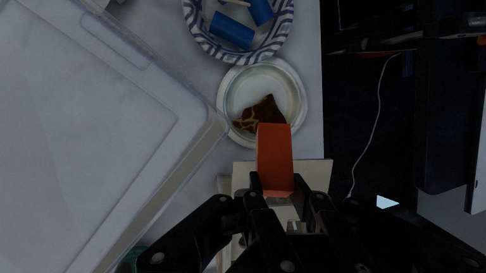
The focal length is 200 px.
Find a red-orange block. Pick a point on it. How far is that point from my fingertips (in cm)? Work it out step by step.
Where the fingertips would meet: at (273, 182), depth ≈ 17.0 cm
Red-orange block: at (280, 172), depth ≈ 15.9 cm
Forward = object depth - fingertip depth = 15.9 - 17.0 = -1.1 cm
Right of the fingertips ≈ 0.4 cm
Down from the fingertips ≈ -1.1 cm
Total distance = sqrt(forward^2 + right^2 + down^2) = sqrt((-1.1)^2 + 0.4^2 + (-1.1)^2) = 1.6 cm
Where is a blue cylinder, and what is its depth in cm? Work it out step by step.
Pixel: (238, 35)
Edges: (212, 21), (251, 40)
Size in pixels = sqrt((251 - 212)^2 + (40 - 21)^2) = 43 px
Real size ≈ 5.9 cm
Distance = focal length * real size / size in pixels = 200 * 5.9 / 43 = 27.4 cm
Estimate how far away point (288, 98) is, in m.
0.35
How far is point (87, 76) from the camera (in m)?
0.18
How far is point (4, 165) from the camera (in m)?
0.18
